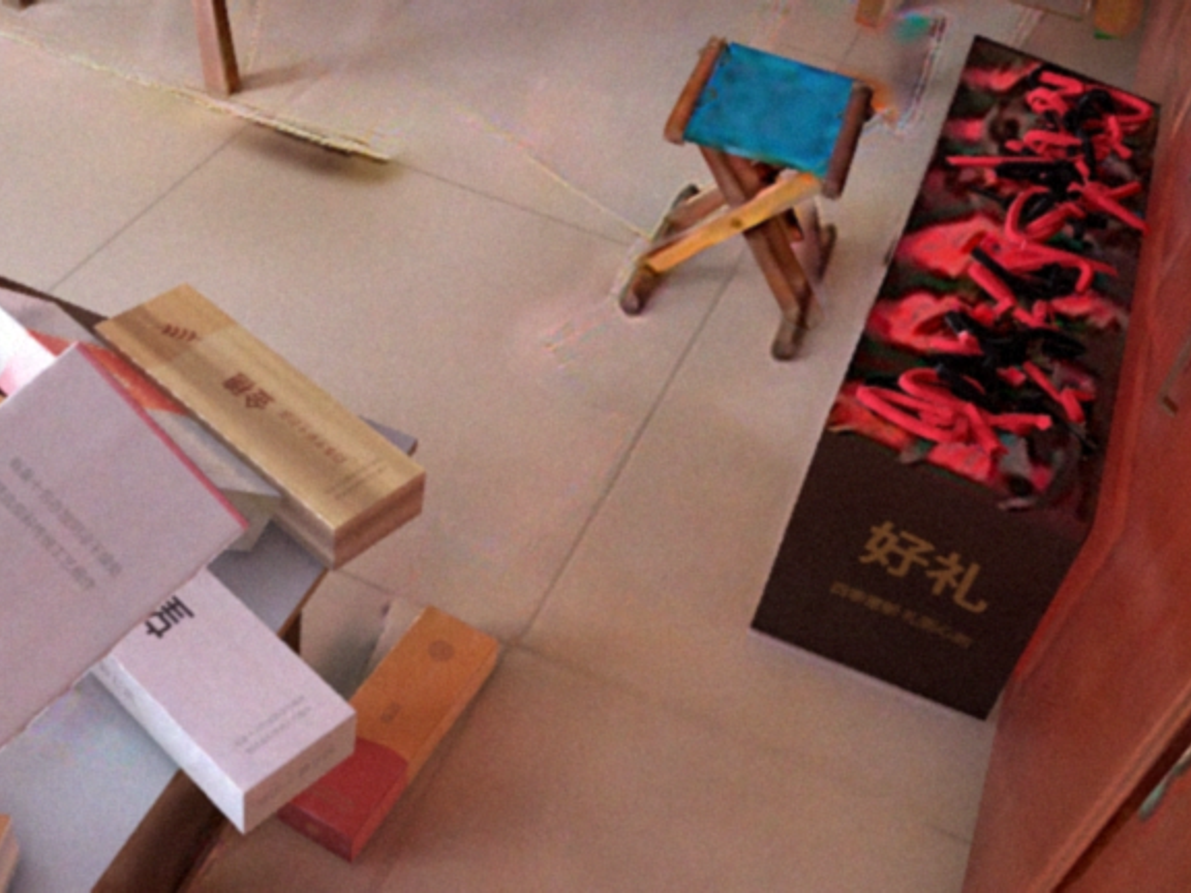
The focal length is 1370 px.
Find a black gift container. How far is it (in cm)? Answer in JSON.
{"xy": [904, 519], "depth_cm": 141.8}
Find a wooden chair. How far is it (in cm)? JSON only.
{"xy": [224, 60], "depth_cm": 223.5}
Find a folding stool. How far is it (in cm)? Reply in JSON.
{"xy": [797, 116], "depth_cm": 190.2}
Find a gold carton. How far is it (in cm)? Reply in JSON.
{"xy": [319, 464], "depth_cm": 100.0}
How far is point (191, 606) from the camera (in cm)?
89.7
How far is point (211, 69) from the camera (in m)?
2.24
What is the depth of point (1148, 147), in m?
1.85
